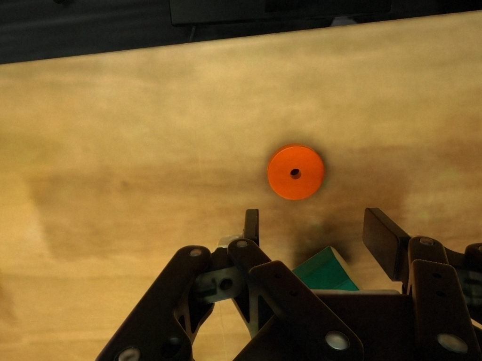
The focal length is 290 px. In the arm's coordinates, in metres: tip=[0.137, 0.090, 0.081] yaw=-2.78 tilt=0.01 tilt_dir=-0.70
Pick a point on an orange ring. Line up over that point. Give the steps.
Orange ring: pixel (286, 162)
Going straight down, the gripper lands at: (299, 197)
Error right in the image ≈ -0.011 m
Error up in the image ≈ 0.029 m
Image right, in the arm's axes = (cos(yaw), sin(yaw)) = (cos(-2.78), sin(-2.78)) = (-0.935, -0.354)
Image up, in the arm's axes = (-sin(yaw), cos(yaw)) = (0.354, -0.935)
Move = error right × image right + error up × image up = -0.011 × (-0.935, -0.354) + 0.029 × (0.354, -0.935) = (0.021, -0.023) m
Goal = tip + move = (0.137, 0.090) + (0.021, -0.023) = (0.158, 0.067) m
Length of the move = √(0.021² + (-0.023)²) = 0.031 m
Lined up before moving (within 0.02 m)? 0.031 ≥ 0.02, so no
